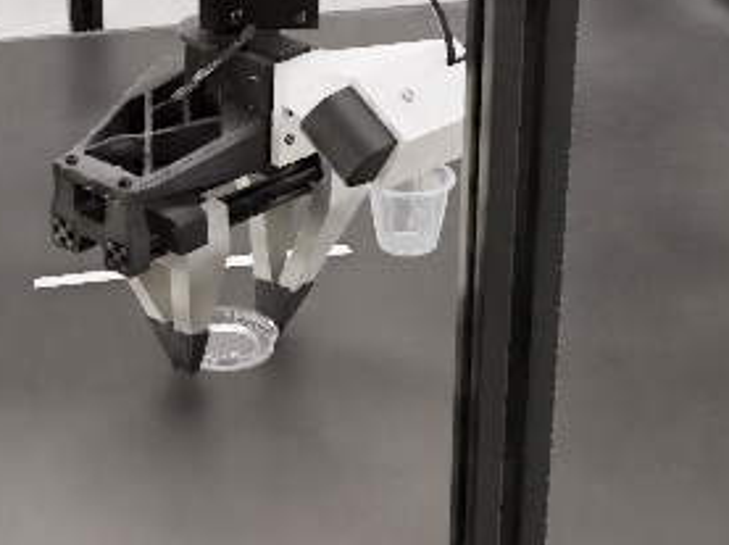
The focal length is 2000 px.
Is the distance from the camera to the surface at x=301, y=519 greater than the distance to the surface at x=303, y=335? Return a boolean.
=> False
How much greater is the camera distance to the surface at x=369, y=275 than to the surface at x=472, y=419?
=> 16.9 inches.
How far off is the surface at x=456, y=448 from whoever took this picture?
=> 19.8 inches.
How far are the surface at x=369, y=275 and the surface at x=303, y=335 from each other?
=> 2.6 inches.
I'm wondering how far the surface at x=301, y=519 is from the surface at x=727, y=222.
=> 13.0 inches.
